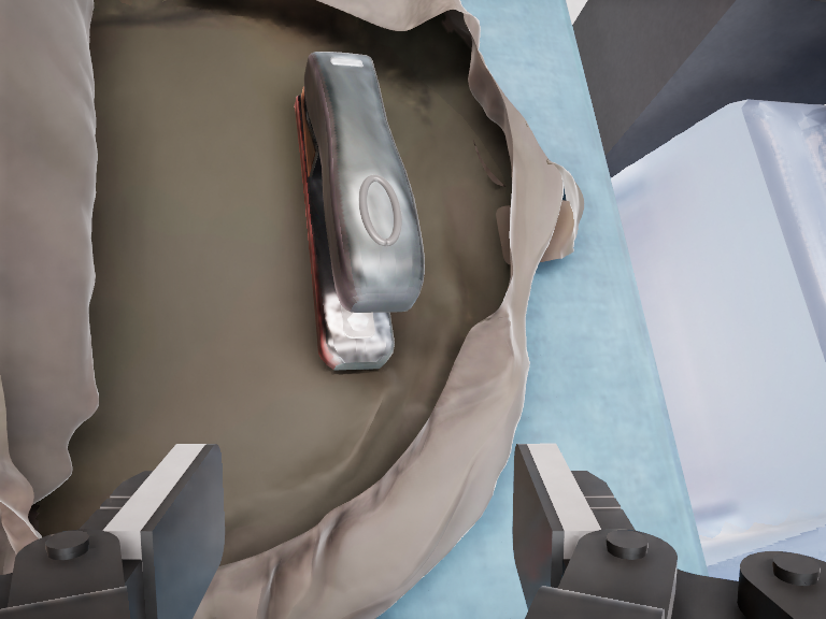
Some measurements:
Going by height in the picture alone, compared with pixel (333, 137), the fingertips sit lower.
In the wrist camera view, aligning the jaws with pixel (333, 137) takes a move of 0.019 meters left and 0.065 meters up.
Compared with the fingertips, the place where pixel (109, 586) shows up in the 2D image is lower.
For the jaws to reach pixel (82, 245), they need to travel 0.089 meters left, 0.033 meters up and 0.107 meters forward.
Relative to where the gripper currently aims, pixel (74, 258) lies 0.088 meters left and 0.030 meters up.
